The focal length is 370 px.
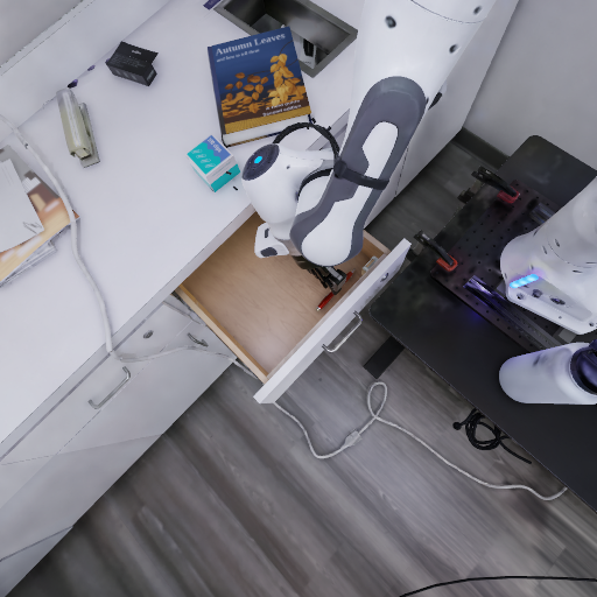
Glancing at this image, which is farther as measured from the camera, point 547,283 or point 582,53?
point 582,53

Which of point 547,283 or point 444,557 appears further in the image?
point 444,557

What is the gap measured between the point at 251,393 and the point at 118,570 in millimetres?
816

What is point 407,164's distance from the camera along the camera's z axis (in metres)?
1.374

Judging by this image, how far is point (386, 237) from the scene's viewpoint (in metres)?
1.628

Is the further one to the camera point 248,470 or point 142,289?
point 248,470

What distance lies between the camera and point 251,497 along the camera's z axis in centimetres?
140.6

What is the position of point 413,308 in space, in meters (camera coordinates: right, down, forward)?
(0.246, 0.021, 0.781)

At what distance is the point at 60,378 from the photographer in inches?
27.48

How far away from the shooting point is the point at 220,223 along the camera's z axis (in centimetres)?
75.0

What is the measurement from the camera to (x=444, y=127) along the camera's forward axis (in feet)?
4.618

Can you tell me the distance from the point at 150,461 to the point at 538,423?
1.381 meters

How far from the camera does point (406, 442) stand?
139.8 centimetres

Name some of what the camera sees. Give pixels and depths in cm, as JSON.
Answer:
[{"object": "magazine", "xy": [40, 198], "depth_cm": 78.5}, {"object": "cabinet door", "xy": [32, 555], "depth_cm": 122.1}, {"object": "white bottle", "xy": [519, 372], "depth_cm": 64.0}, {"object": "dark blue book", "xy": [243, 76], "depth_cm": 78.9}, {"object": "white cable", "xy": [352, 439], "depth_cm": 139.8}]

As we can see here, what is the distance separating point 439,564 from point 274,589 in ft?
1.941

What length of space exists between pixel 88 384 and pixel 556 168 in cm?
113.4

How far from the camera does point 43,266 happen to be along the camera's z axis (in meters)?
0.768

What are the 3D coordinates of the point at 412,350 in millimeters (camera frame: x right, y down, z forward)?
(236, 108, 758)
